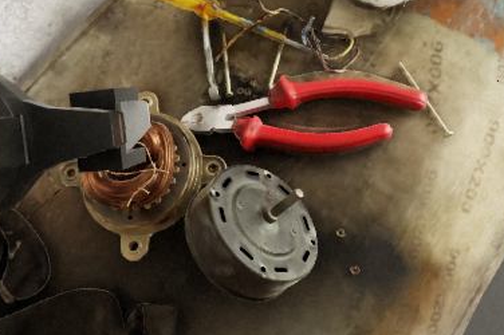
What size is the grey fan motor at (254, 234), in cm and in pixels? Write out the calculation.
Real size ≈ 8.7 cm
Edges: (209, 183), (296, 281)
Apparent size = √((296 - 209)² + (281 - 183)²) = 131 px
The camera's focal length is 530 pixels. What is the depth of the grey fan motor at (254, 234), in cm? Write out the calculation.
Depth = focal length · real size / apparent size = 530 · 8.7 / 131 = 35.2 cm
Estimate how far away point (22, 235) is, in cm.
45.3
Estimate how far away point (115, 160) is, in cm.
25.3
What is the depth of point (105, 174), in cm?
39.5
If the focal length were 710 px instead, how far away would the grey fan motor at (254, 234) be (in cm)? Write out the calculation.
Depth = focal length · real size / apparent size = 710 · 8.7 / 131 = 47.2 cm
